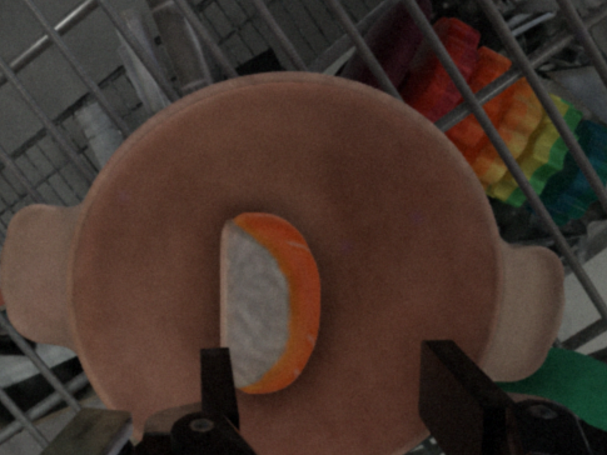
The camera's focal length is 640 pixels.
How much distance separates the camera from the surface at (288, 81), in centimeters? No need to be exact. 17cm.
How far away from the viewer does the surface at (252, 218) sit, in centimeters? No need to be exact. 20cm.
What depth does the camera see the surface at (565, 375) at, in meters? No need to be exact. 0.21m.
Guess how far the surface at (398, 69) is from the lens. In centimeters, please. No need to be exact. 58cm.
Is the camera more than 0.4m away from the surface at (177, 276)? No.
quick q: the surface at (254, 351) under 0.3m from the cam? Yes.
